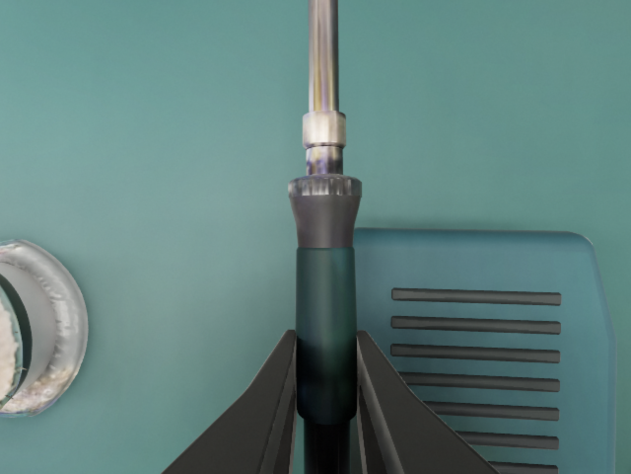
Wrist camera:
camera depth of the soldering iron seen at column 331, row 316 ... 0.10 meters
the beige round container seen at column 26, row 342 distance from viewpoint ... 0.20 meters
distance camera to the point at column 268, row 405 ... 0.07 meters
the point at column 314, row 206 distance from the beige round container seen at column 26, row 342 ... 0.21 meters
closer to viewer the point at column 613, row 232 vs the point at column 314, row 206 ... The point at column 314, row 206
